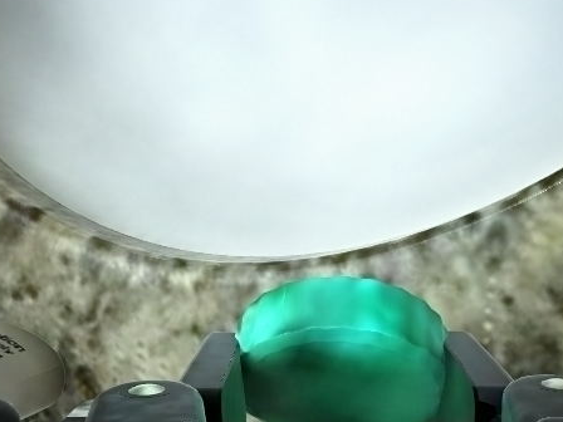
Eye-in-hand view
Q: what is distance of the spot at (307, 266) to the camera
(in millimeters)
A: 211 millimeters
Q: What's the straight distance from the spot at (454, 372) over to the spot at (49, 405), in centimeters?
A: 17.1 centimeters
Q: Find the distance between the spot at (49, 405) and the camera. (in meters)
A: 0.239 meters
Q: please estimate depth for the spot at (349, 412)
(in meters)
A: 0.120 meters
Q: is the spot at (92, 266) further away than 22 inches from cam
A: Nope
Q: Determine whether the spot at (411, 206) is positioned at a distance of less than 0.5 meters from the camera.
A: Yep
